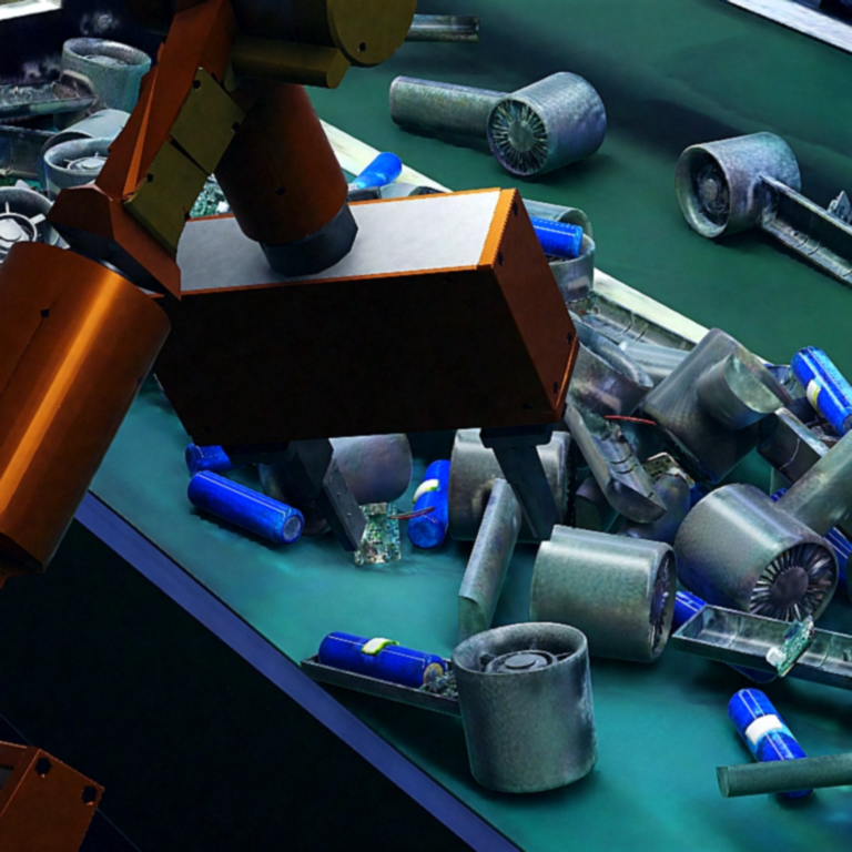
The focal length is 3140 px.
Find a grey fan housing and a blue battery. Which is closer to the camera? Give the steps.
Grey fan housing: pixel (504, 714), depth ≈ 121.8 cm
Blue battery: pixel (819, 373), depth ≈ 143.4 cm
Comparison: 121.8 < 143.4
Answer: grey fan housing
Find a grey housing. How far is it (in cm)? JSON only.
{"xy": [724, 182], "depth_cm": 177.1}
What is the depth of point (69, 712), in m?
2.797
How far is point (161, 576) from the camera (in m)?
1.459
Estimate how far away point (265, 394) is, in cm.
121.7
